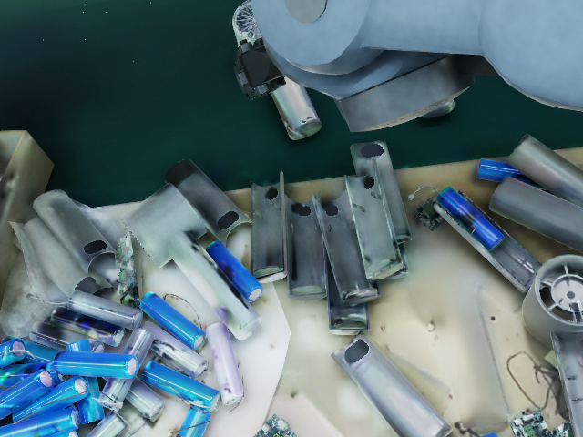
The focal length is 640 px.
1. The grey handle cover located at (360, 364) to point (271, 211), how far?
16.7 cm.
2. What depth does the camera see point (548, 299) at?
51.2 cm.
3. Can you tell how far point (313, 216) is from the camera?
57.5 cm.
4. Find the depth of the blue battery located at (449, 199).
54.0 cm.
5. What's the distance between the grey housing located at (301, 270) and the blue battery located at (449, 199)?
14.0 cm.
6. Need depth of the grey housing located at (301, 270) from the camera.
55.1 cm.
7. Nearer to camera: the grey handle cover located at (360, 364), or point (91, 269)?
The grey handle cover located at (360, 364).
